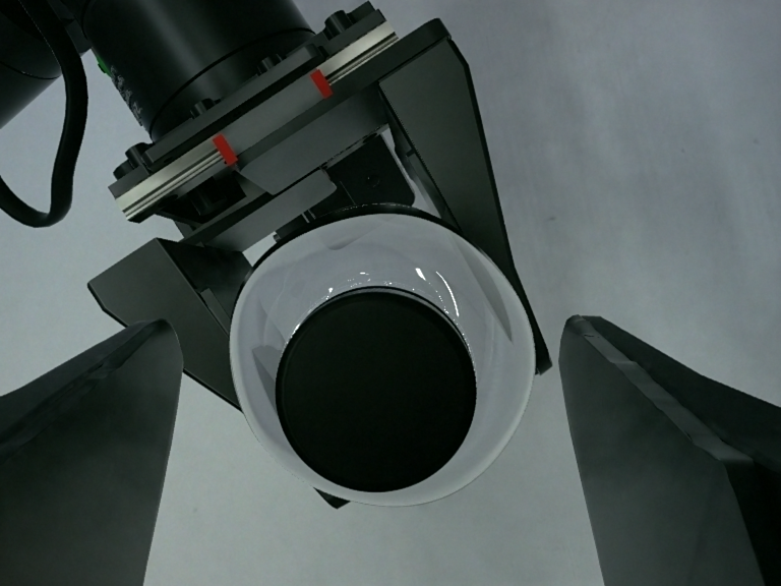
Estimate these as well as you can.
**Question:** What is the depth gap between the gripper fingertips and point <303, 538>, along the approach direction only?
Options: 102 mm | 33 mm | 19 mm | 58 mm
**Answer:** 102 mm

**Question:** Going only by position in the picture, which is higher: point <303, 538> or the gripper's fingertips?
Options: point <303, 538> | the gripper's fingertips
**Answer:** the gripper's fingertips

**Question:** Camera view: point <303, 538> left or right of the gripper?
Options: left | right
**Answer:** left

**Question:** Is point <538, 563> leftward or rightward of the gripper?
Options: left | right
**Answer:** right

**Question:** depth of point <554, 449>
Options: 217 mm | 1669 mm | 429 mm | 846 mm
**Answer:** 429 mm

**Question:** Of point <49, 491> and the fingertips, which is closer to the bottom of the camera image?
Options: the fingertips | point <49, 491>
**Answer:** point <49, 491>

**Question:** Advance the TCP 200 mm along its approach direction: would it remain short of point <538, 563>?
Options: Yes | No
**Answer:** No

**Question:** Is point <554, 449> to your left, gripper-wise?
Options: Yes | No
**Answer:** No

